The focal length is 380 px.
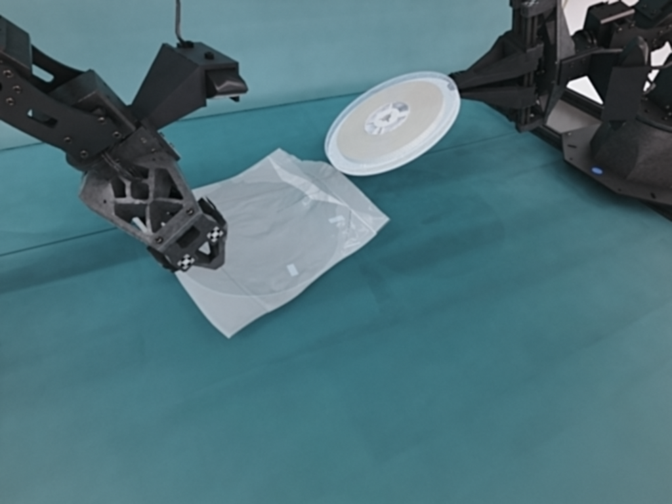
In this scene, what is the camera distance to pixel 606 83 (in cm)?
39.9

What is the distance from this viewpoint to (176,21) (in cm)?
28.0

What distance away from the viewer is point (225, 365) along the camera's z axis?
325 mm

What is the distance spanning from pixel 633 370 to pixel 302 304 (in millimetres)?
308

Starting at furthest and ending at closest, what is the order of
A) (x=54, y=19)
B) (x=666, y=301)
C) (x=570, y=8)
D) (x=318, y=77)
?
(x=570, y=8), (x=318, y=77), (x=54, y=19), (x=666, y=301)

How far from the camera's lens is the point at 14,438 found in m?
0.277

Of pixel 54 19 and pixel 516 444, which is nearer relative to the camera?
pixel 516 444

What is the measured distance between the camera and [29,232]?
0.423 metres

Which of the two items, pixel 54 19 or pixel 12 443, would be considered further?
pixel 54 19

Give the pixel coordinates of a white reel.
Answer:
(430, 115)

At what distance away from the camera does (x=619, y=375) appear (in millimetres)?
339

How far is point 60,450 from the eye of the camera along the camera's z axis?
27.3 cm

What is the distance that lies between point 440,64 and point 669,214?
1.556ft

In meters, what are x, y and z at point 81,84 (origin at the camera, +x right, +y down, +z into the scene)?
(-0.161, -0.105, 0.240)

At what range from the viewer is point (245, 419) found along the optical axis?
295 mm

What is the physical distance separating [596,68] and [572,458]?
385 millimetres

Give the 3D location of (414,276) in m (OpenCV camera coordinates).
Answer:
(0.084, 0.026, 0.408)

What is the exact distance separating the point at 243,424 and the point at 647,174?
0.574 metres
